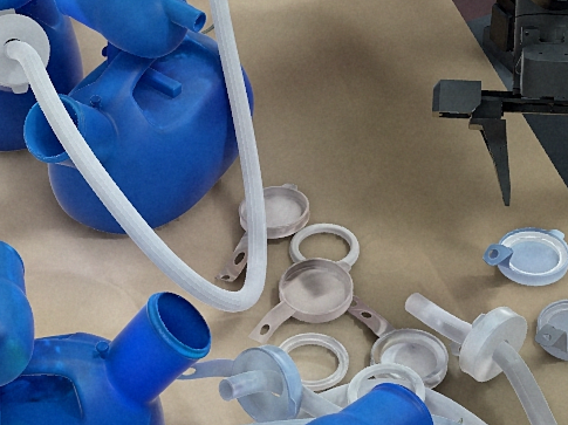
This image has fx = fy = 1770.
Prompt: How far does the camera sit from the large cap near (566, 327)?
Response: 144cm from the camera.

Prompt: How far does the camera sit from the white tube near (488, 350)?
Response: 134cm from the camera.

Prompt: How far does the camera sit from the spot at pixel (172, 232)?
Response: 153cm from the camera.

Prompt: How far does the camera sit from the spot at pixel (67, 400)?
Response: 126cm from the camera.

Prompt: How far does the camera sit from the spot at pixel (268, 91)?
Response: 168cm from the camera.

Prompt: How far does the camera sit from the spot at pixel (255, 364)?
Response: 131cm from the camera.

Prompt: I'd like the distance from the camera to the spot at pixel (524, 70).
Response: Estimated at 139cm.

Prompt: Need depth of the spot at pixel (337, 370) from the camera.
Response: That's 140cm.

